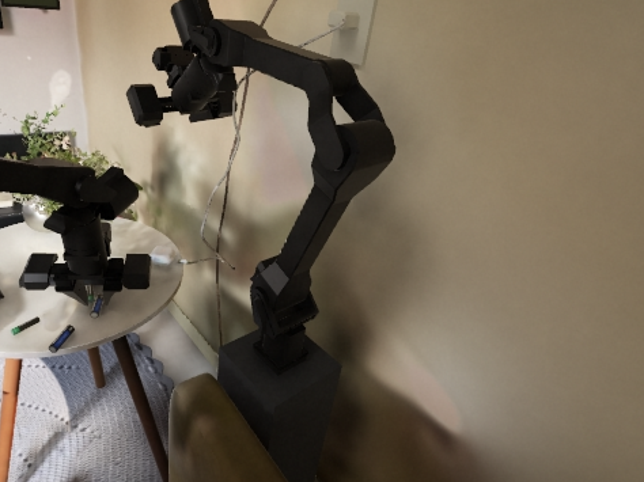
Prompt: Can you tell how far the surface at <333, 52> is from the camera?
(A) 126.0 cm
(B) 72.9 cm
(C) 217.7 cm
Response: B

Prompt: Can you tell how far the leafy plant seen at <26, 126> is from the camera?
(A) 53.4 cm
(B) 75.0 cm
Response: B

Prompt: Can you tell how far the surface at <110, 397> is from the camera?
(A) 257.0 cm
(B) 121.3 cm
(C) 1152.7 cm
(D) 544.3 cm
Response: B

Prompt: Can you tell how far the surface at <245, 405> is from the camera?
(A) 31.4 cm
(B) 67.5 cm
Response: B

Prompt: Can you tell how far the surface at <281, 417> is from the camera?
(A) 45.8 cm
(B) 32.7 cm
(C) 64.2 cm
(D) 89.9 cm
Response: C

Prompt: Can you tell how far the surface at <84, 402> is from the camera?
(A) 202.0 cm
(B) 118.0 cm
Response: B

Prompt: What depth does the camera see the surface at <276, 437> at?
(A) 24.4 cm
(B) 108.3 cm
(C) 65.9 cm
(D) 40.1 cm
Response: C

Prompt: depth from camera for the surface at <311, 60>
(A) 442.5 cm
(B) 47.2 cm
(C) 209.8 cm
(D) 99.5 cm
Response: B

